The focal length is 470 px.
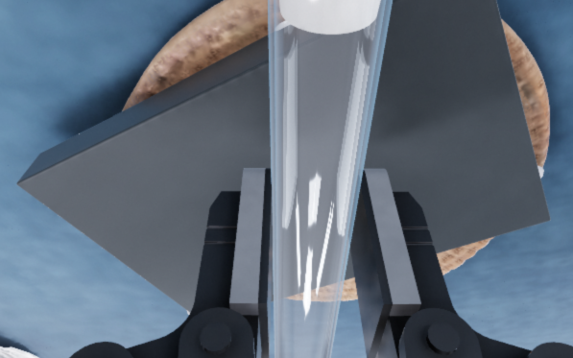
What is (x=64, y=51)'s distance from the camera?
0.471 ft

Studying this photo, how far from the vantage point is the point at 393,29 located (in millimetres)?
110

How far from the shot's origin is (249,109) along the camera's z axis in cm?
12.6

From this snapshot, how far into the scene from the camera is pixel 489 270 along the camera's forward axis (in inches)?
8.95

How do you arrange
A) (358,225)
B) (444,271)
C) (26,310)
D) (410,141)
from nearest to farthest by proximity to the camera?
(358,225)
(410,141)
(444,271)
(26,310)

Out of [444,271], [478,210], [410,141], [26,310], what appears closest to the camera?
[410,141]

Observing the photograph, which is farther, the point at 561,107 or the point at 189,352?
the point at 561,107

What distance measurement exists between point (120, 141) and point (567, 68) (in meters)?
0.140

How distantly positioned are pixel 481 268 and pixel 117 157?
0.176 meters

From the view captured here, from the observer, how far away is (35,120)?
6.38 inches

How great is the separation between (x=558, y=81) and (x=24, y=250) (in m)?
0.228

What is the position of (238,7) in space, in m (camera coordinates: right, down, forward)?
(-0.013, -0.046, 0.125)

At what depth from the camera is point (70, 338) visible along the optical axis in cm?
27.3

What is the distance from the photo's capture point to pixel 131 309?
251 mm

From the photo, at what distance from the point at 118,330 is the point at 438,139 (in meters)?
0.217

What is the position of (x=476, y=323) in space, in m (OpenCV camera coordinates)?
(0.107, 0.082, 0.264)

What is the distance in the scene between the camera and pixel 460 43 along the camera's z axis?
113 millimetres

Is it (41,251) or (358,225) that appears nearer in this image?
(358,225)

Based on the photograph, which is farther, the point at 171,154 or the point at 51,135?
the point at 51,135

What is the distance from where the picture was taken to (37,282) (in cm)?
23.2

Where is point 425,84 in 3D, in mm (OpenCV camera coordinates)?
(36, -24, 121)

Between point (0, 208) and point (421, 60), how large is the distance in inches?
6.97

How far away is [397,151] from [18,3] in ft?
0.385
